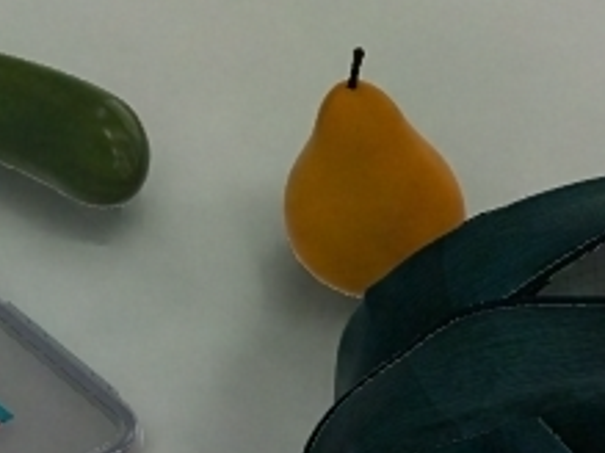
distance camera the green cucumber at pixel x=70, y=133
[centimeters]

151 cm

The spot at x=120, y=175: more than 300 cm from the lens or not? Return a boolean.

false

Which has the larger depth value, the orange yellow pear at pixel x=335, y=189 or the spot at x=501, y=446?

the orange yellow pear at pixel x=335, y=189

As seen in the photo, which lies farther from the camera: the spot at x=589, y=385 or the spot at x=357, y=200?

the spot at x=357, y=200

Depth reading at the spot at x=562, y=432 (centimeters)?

117 cm

